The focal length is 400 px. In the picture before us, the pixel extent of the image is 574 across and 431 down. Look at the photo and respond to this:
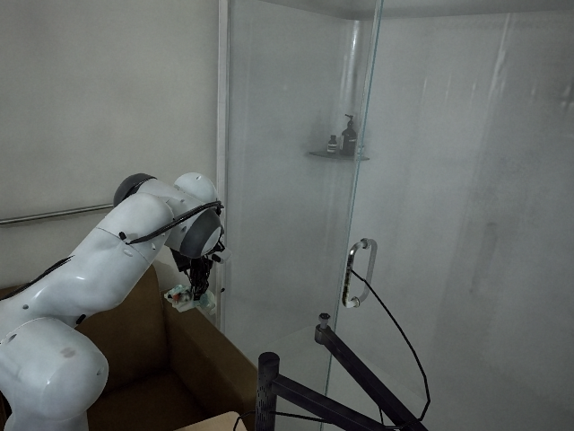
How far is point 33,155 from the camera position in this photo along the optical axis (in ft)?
4.28

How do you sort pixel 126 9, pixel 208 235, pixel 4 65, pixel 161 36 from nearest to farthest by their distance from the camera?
1. pixel 208 235
2. pixel 4 65
3. pixel 126 9
4. pixel 161 36

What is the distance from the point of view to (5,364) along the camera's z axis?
518 millimetres

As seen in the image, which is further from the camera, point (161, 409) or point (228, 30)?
point (228, 30)

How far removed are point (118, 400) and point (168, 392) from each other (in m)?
0.17

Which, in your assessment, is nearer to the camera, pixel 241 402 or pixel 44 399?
pixel 44 399

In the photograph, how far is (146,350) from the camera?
1.54 meters

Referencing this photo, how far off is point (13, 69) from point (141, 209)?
909 mm

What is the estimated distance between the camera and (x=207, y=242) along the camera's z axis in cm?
76.5

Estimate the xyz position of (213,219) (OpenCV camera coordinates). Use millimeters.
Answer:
(-143, 8, 772)

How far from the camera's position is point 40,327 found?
55.4 cm

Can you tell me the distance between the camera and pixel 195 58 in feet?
5.10

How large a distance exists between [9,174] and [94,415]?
0.85 meters

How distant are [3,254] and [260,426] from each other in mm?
1151

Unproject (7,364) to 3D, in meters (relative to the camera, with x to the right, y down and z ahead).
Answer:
(-0.362, 0.192, 0.517)

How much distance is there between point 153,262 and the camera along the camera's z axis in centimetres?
170.6

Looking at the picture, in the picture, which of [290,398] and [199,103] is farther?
[199,103]

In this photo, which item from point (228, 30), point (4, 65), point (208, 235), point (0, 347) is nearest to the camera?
point (0, 347)

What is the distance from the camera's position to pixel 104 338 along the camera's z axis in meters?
1.43

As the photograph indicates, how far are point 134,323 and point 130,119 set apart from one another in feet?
2.49

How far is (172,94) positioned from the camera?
1.54 meters

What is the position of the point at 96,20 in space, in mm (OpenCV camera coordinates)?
(-622, -637, 1301)

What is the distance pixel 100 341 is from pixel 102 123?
0.78 metres
